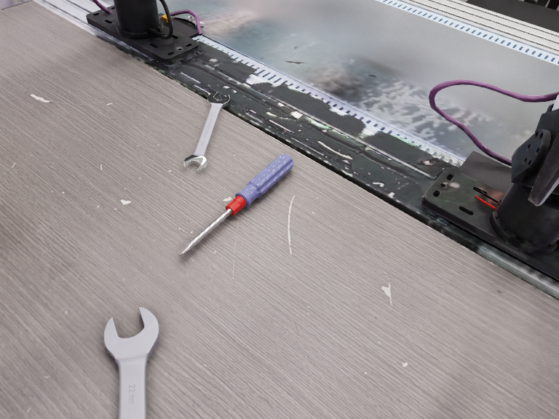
Prompt: depth check: the large grey wrench located at x=132, y=394 beyond the spot at pixel x=456, y=182? Yes or no?
Response: no

Prompt: depth check: the spot at pixel x=2, y=299 beyond the small silver wrench located at x=205, y=136? Yes or no?
Response: no

Prompt: depth check: the spot at pixel x=250, y=77 beyond the spot at pixel x=216, y=141? Yes or no?
Response: yes

Prompt: depth check: the spot at pixel x=12, y=304 beyond the spot at pixel x=357, y=23? Yes or no?
Response: no

Prompt: Give the depth of the spot at pixel x=290, y=67 relative to the camera. Tell me briefly.
Response: It's 0.68 metres away.

